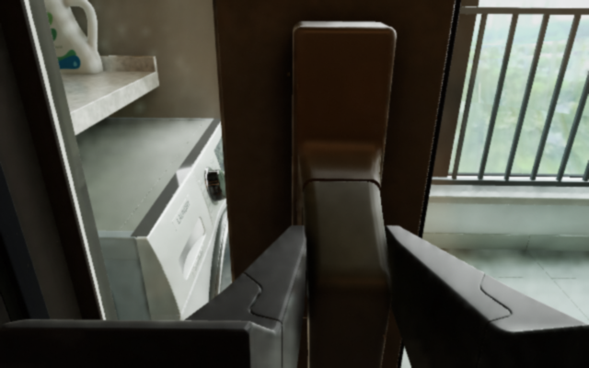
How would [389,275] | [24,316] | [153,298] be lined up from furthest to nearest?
[153,298] > [24,316] > [389,275]

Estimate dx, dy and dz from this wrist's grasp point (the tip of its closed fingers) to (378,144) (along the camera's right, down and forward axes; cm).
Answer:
(1.5, -2.9, 1.1)

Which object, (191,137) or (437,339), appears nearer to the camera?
(437,339)

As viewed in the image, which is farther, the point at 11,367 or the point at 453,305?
the point at 453,305

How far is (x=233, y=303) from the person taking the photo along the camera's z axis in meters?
0.067

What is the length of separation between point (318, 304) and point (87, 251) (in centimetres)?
30.6

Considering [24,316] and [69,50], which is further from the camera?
[69,50]

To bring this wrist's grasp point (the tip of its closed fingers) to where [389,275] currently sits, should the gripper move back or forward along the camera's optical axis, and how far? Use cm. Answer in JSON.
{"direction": "back", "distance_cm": 1.8}

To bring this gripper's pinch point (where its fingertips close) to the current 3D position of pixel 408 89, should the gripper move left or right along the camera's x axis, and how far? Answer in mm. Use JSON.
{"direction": "right", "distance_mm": 28}

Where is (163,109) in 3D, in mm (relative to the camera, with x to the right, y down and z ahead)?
(-369, -208, 1127)

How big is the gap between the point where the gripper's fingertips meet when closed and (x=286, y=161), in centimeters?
4.7

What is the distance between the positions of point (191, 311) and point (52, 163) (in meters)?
0.421

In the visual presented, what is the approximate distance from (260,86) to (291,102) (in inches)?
0.47

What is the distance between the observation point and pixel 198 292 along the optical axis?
0.657 metres

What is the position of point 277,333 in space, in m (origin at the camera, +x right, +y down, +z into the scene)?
(-0.002, 0.021, 0.057)

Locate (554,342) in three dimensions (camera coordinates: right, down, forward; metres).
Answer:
(0.031, 0.019, 0.048)

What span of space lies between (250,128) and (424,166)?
67mm

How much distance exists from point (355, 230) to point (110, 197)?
23.99 inches

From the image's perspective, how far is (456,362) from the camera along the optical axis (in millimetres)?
71

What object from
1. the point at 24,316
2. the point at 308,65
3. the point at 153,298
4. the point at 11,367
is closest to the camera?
the point at 11,367

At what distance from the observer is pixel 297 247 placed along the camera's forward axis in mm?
92

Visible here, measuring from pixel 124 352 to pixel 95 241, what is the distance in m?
0.389

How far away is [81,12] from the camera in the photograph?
102.5 centimetres

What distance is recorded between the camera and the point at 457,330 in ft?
0.231

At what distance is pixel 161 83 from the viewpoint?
3.596 ft

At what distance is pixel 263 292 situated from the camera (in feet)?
0.232

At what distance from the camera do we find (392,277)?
10.1cm
